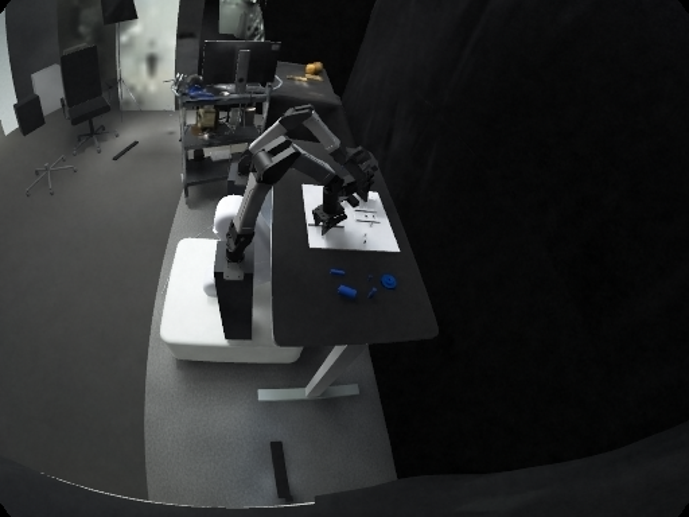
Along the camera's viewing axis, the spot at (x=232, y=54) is 5 feet out.
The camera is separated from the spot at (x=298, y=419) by 5 feet.
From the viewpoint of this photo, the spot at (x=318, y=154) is 5 feet away.
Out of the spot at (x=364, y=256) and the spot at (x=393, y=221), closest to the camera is the spot at (x=364, y=256).
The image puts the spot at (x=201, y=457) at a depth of 4 feet.
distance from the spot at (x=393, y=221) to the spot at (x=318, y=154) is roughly 2 feet
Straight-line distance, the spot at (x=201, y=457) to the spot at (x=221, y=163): 7 feet.
